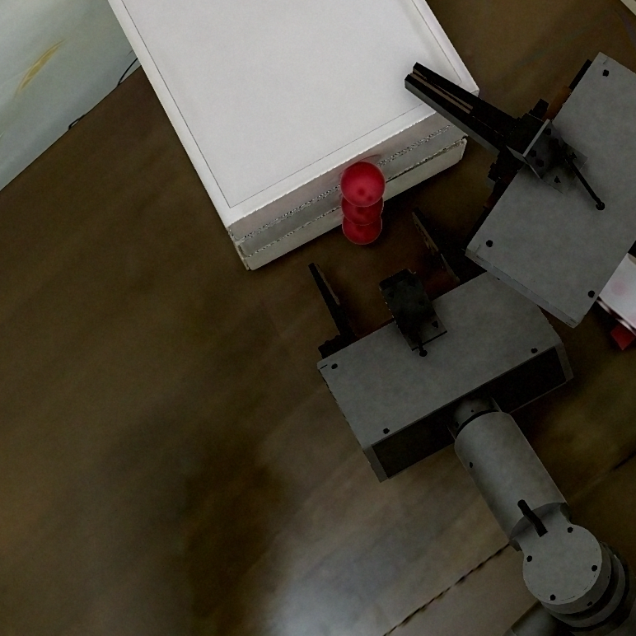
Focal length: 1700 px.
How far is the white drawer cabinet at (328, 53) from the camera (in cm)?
109.5
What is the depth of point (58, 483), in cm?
127.7
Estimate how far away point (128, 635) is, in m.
1.259
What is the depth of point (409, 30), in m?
1.097
